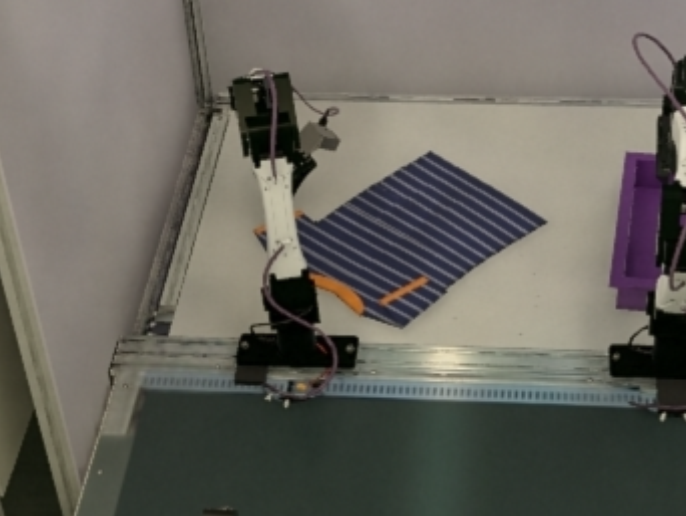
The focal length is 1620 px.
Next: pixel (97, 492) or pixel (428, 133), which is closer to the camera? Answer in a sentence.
That would be pixel (97, 492).
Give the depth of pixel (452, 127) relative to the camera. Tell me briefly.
Depth: 3.2 m.
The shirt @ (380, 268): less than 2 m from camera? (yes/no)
no
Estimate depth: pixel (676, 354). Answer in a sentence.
It's 2.5 m away.
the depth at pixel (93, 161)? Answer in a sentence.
Its depth is about 2.6 m.
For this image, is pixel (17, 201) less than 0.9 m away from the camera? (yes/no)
no
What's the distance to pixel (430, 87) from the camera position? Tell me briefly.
Roughly 3.3 m from the viewpoint.
